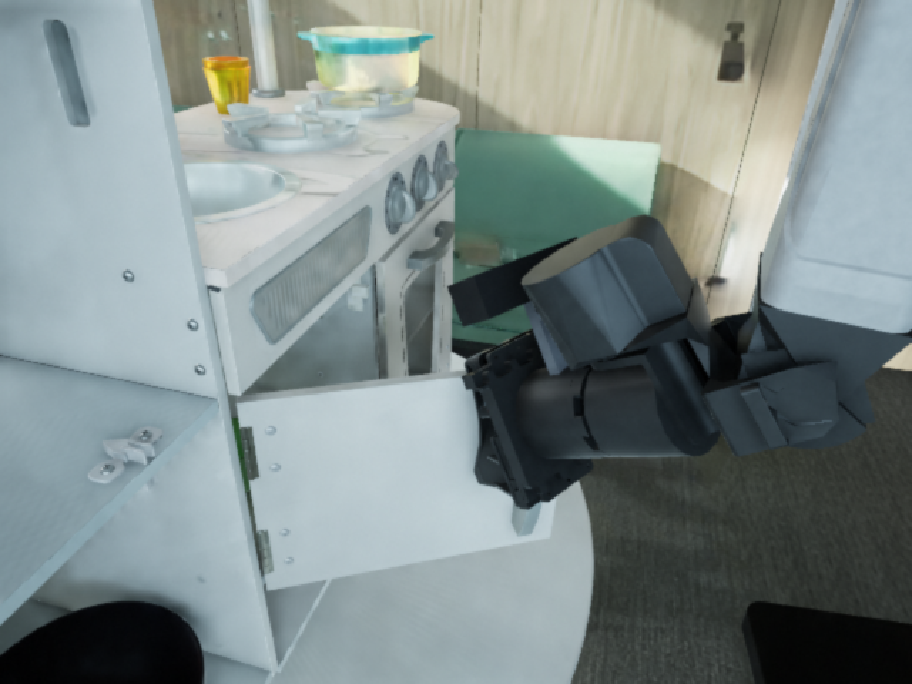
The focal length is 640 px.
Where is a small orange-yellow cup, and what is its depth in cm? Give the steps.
Position in the image: (225, 84)
Opposite edges: (209, 86), (249, 86)
Span in pixels = 249 − 209 = 40 px
Physical span ≈ 4.2 cm
Depth = focal length × physical span / span in pixels = 640 × 4.2 / 40 = 67.2 cm
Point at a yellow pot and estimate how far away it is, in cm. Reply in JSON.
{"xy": [341, 49], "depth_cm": 70.2}
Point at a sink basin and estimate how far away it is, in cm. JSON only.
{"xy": [213, 180], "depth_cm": 55.8}
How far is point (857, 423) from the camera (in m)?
0.271
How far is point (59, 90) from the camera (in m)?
0.326
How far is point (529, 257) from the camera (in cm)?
37.3
